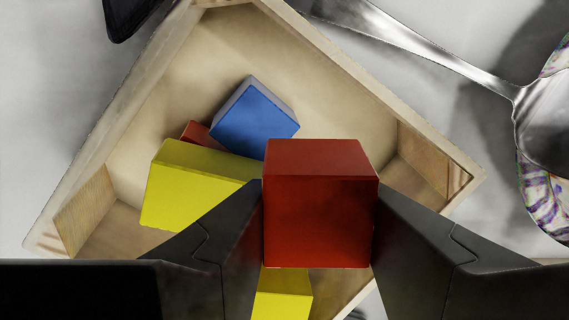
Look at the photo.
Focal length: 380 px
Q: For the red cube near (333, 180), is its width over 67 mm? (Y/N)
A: N
